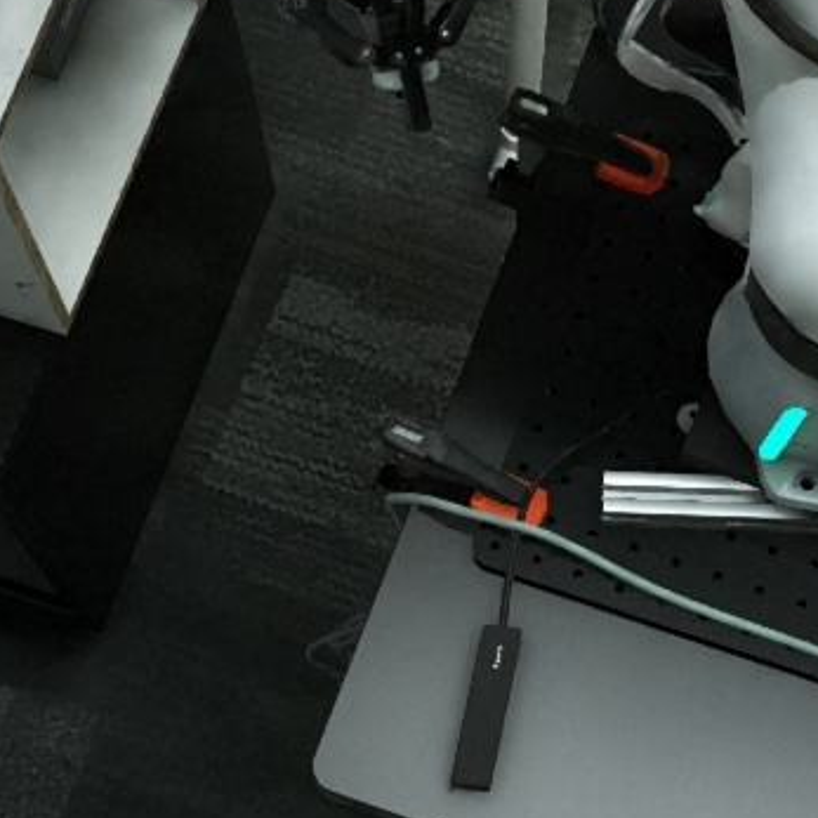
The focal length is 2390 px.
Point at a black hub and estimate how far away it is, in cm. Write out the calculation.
Pixel: (475, 779)
Endpoints: (469, 789), (504, 627)
Size in the image = sqrt((504 - 469)^2 + (789 - 627)^2) = 166 px
Actual size: about 9.4 cm
Depth = focal length * actual size / size in the image = 2390 * 9.4 / 166 = 135.3 cm
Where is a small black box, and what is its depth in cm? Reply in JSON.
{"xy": [62, 34], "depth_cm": 189.1}
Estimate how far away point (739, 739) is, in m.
1.36
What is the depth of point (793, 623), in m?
1.37
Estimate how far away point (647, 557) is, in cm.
137.7
